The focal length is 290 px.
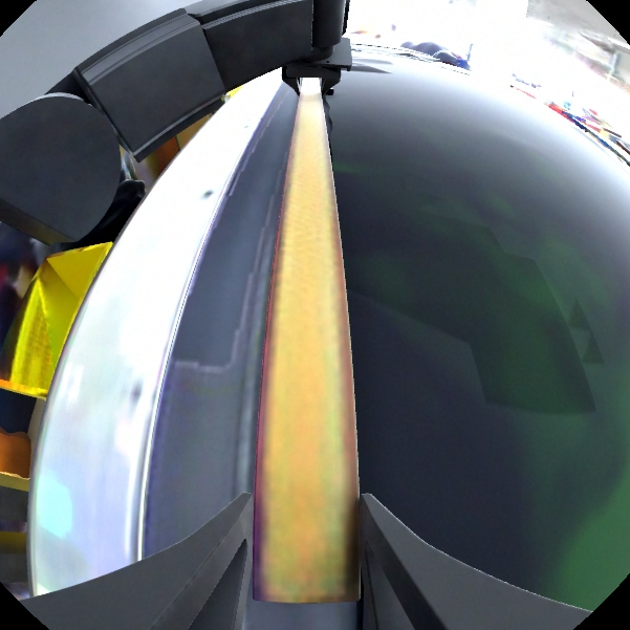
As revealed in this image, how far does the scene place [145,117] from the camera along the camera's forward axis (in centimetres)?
12.3

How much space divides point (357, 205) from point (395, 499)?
213mm

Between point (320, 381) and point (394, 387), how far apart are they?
0.202 ft

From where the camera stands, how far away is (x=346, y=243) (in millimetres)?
200

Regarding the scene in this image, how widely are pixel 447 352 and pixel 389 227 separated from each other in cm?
10.9

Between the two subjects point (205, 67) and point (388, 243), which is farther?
point (388, 243)

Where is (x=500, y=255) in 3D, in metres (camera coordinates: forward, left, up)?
(0.200, -0.155, 0.049)

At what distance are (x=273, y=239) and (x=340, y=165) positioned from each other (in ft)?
0.42

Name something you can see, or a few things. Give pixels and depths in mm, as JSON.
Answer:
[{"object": "long yellow strip", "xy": [320, 369], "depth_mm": 100}]

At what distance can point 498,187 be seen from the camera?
0.877 feet

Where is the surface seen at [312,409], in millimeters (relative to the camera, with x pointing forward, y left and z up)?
(91, 1, -31)

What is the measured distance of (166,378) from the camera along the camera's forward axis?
148 millimetres

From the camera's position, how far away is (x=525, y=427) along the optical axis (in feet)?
0.41

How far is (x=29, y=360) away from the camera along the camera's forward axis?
69.2 centimetres

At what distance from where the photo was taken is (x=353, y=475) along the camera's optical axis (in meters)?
0.08

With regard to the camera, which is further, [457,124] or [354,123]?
[457,124]

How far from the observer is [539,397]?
13.3 centimetres

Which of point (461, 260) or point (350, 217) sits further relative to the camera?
point (350, 217)
